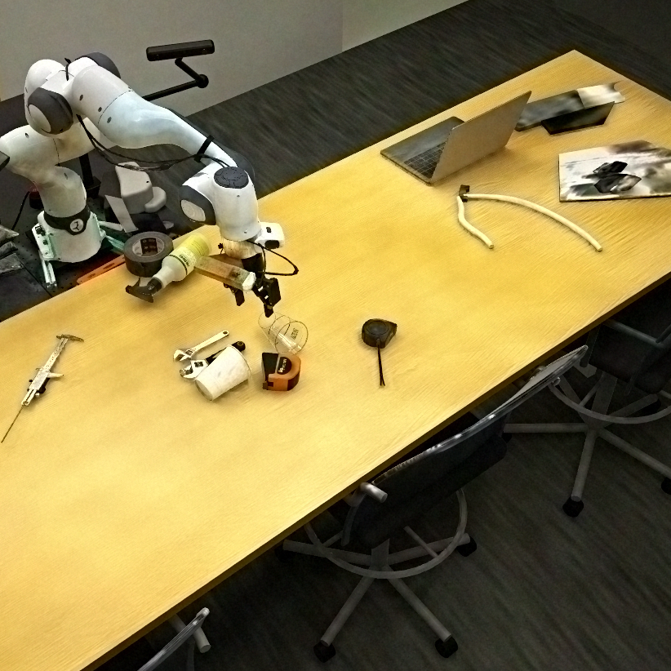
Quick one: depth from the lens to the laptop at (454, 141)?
Its depth is about 251 centimeters.
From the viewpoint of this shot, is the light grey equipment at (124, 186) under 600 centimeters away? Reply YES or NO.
YES
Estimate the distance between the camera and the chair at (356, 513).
Estimated at 205 centimeters.
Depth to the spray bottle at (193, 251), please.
The camera is 233 centimeters from the spray bottle at (193, 251).
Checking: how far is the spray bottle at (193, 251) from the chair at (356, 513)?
My estimate is 78 centimeters.
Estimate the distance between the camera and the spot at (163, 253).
It's roughly 234 centimeters from the lens.
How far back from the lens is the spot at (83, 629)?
That's 164 centimeters.
